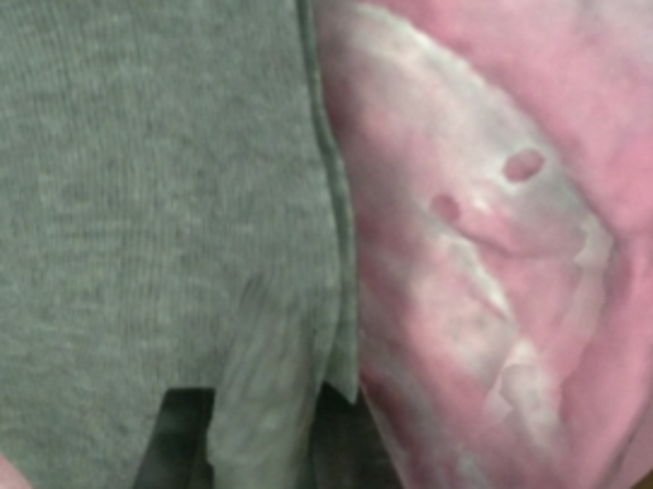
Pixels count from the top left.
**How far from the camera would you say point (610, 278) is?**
Around 0.107m

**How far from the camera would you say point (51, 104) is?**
Around 0.122m

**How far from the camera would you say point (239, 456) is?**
Around 0.091m

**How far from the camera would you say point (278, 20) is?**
Around 0.092m

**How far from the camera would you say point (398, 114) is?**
Around 0.102m

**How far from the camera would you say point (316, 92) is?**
Around 0.095m

